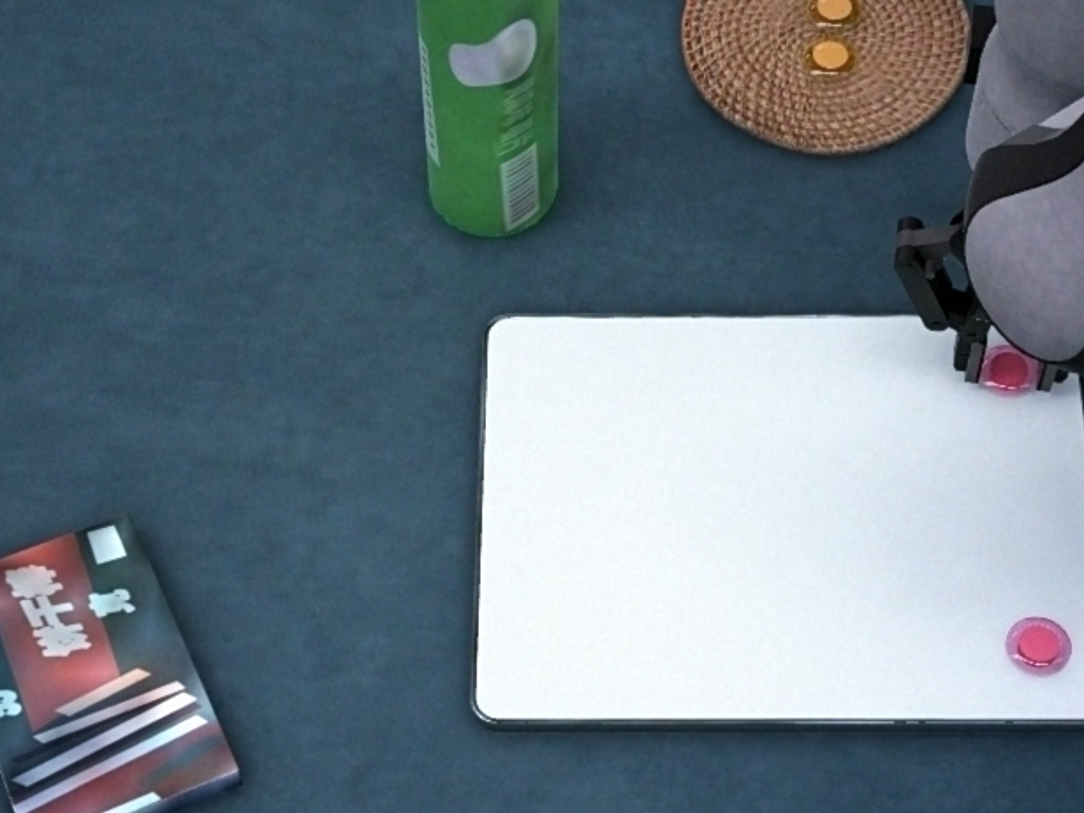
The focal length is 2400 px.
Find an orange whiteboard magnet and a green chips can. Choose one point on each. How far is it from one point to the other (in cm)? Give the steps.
Orange whiteboard magnet: at (824, 62), depth ~ 128.5 cm
Green chips can: at (514, 159), depth ~ 118.9 cm
Gap in the image plane ~ 17.6 cm
Depth gap = 128.5 - 118.9 = 9.6 cm
Straight-line distance = sqrt(gap in the image plane**2 + depth gap**2) = sqrt(17.6**2 + 9.6**2) = 20.0 cm
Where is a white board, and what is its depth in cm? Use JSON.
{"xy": [724, 446], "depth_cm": 116.9}
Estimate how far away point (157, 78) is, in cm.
129.5
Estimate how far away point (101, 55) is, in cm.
130.3
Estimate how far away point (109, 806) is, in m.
1.06
